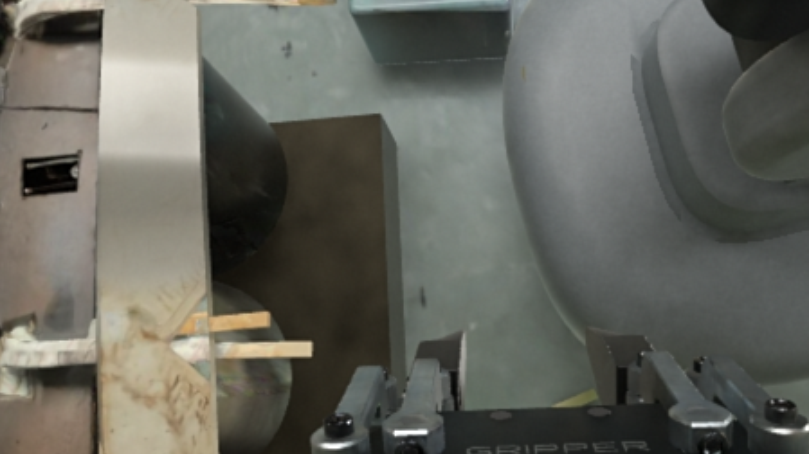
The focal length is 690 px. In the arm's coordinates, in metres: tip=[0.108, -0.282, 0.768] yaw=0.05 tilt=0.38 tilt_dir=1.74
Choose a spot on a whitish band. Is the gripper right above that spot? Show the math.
Whitish band: at (20, 355)
Going straight down, the gripper lands at: (528, 378)
Gap right in the picture ~ -0.327 m
Gap up in the picture ~ 0.016 m
Picture right, in the arm's axes = (cos(yaw), sin(yaw)) = (cos(0.05), sin(0.05)) = (0.999, 0.050)
Picture up, in the arm's axes = (-sin(yaw), cos(yaw)) = (-0.050, 0.999)
Move = gap right * picture right + gap up * picture up = -0.327 * (0.999, 0.050) + 0.016 * (-0.050, 0.999) = (-0.327, 0.000) m
Goal = tip + move = (0.108, -0.282) + (-0.327, 0.000) = (-0.219, -0.282) m
Distance to move = sqrt((-0.327)**2 + 0.000**2) = 0.327 m
Lined up (within 0.02 m)? 0.327 >= 0.02, so no
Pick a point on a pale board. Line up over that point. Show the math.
Pale board: at (141, 258)
Going straight down, the gripper lands at: (528, 378)
Gap right in the picture ~ -0.236 m
Gap up in the picture ~ 0.072 m
Picture right, in the arm's axes = (cos(yaw), sin(yaw)) = (cos(0.05), sin(0.05)) = (0.999, 0.050)
Picture up, in the arm's axes = (-sin(yaw), cos(yaw)) = (-0.050, 0.999)
Move = gap right * picture right + gap up * picture up = -0.236 * (0.999, 0.050) + 0.072 * (-0.050, 0.999) = (-0.239, 0.060) m
Goal = tip + move = (0.108, -0.282) + (-0.239, 0.060) = (-0.131, -0.222) m
Distance to move = sqrt((-0.239)**2 + 0.060**2) = 0.246 m
Lined up before the move (within 0.02 m)? 0.246 >= 0.02, so no
